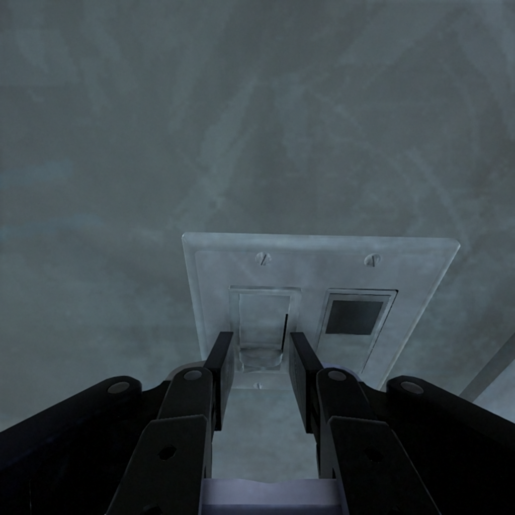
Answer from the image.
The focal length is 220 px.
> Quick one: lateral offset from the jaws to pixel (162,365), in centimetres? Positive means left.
6.3
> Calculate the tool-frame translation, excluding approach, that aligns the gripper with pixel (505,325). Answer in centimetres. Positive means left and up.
[-13.3, 1.0]
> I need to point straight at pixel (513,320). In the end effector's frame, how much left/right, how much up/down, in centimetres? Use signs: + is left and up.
[-13.5, 1.3]
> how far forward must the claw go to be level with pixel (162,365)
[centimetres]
3.0
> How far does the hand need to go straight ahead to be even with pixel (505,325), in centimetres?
1.0
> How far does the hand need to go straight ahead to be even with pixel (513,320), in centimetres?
0.8
